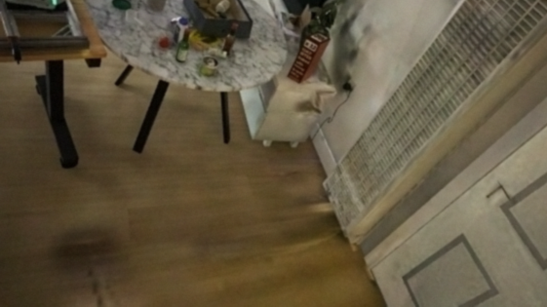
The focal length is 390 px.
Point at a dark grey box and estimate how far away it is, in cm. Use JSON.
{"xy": [244, 18], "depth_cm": 218.3}
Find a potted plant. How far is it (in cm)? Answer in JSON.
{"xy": [314, 22], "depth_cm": 226.6}
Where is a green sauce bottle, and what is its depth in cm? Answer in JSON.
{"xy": [180, 55], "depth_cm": 179.6}
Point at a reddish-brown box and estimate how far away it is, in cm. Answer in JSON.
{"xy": [306, 68], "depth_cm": 227.0}
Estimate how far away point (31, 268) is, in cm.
169.5
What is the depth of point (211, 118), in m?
2.701
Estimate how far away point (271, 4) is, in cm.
284.2
